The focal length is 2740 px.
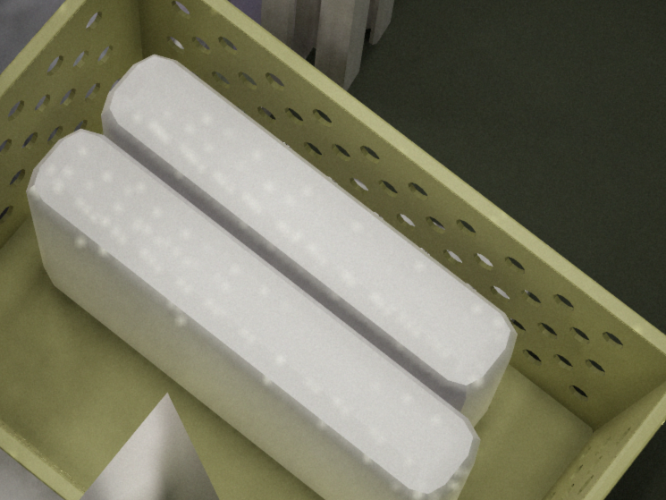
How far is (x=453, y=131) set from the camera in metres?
1.095

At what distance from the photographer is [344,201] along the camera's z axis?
37.65 inches

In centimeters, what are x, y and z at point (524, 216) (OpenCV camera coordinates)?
(7.6, -1.3, 108.6)

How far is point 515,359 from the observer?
3.434ft

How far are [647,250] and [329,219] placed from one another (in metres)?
0.183

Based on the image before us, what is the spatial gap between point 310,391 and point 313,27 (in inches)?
8.06

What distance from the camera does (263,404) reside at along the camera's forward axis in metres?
0.957

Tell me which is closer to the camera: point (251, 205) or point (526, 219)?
point (251, 205)

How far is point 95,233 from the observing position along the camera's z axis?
3.082ft

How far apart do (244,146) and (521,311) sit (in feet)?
0.417

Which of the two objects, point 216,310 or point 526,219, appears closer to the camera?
point 216,310

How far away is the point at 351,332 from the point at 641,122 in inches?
8.48

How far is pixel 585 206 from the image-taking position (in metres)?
1.088

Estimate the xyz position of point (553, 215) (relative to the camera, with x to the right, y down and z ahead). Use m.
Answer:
(0.087, -0.014, 1.087)

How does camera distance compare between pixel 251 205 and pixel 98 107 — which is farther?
pixel 98 107

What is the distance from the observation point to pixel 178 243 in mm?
937

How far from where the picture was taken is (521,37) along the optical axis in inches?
43.55
